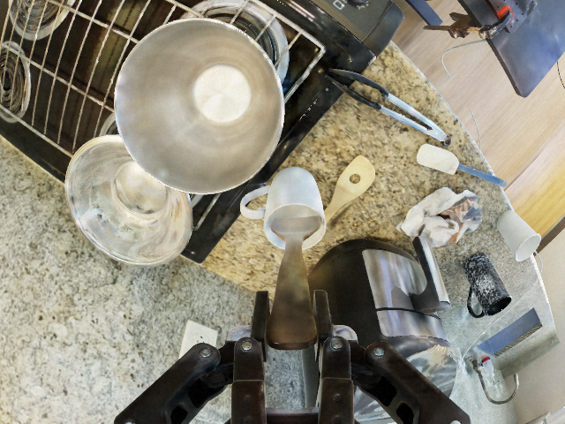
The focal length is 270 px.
Which has the lower depth value, the black speckled mug at [485, 291] or the silver bowl at [187, 150]? silver bowl
How much distance lies between the light wooden spatula at [341, 193] and pixel [218, 325], point to point? In m, please. No need to be exact. Digits only. 0.38
Estimate the real-world distance between the black speckled mug at [485, 291] and the wire rack at [305, 34]. In m, please. No need to be exact. Digits only. 0.67
Which sits in front relative to the camera, the light wooden spatula at [341, 193] or pixel [354, 76]? pixel [354, 76]
Out of the wire rack at [305, 34] and the crumpled patterned cloth at [453, 209], which is closer in? wire rack
Relative to the camera, is pixel [77, 172] farther off than pixel [450, 173]? Reply YES or NO. NO
depth from camera for pixel [218, 325]
In m, please. No need to be exact. Digits only. 0.54
Depth estimate for pixel [394, 223], please. In m, please. No need to be exact. Digits only. 0.53
